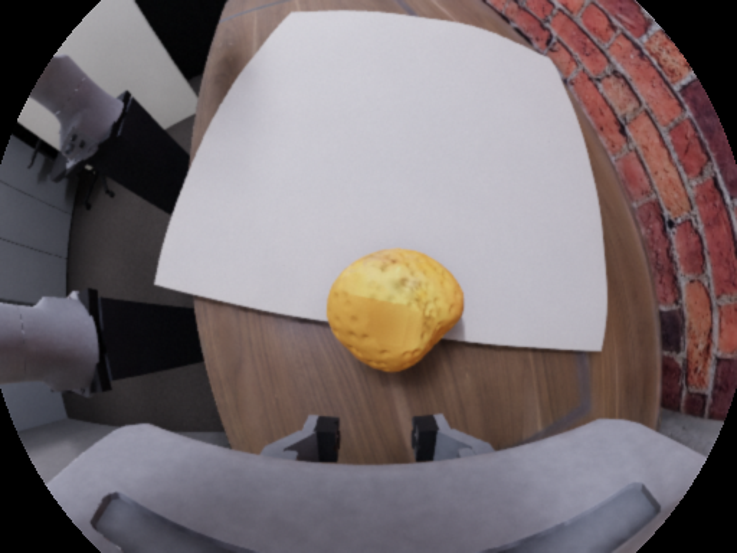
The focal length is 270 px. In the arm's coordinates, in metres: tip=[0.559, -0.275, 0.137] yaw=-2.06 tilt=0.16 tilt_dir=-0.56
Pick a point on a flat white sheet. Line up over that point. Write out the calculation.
Flat white sheet: at (442, 141)
Where the gripper would land: (370, 368)
Gap right in the picture ≈ 0.095 m
Gap up in the picture ≈ 0.275 m
Picture right, in the arm's axes = (cos(yaw), sin(yaw)) = (cos(-2.06), sin(-2.06)) = (-0.470, -0.883)
Picture up, in the arm's axes = (-sin(yaw), cos(yaw)) = (0.883, -0.470)
Move = gap right × picture right + gap up × picture up = 0.095 × (-0.470, -0.883) + 0.275 × (0.883, -0.470) = (0.198, -0.213) m
New position = tip + move = (0.559, -0.275) + (0.198, -0.213) = (0.757, -0.488) m
Distance to move = √(0.198² + (-0.213)²) = 0.291 m
Lined up to begin with (within 0.02 m)? 0.291 ≥ 0.02, so no
